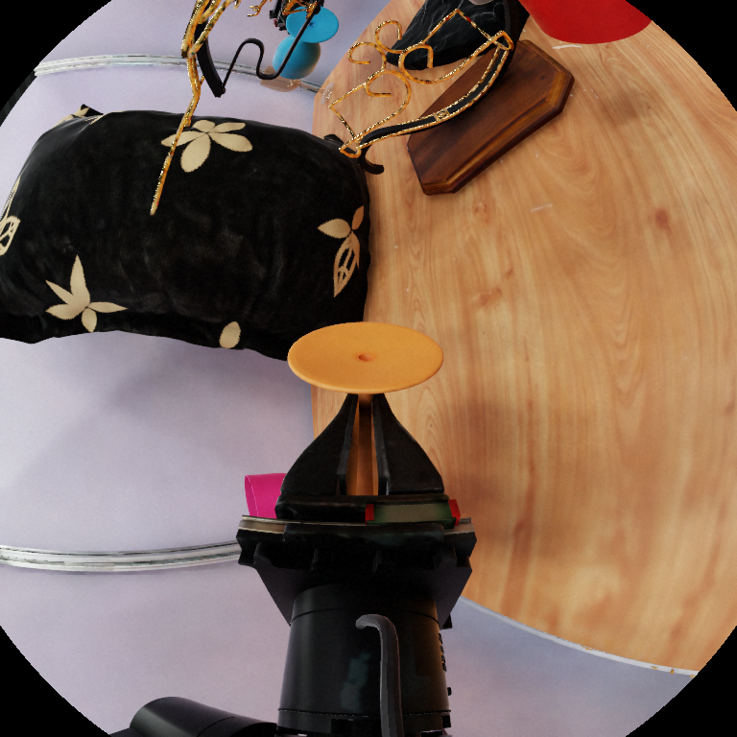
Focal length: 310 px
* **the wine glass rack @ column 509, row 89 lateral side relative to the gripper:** Right
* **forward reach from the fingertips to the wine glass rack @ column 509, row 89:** 12.7 centimetres
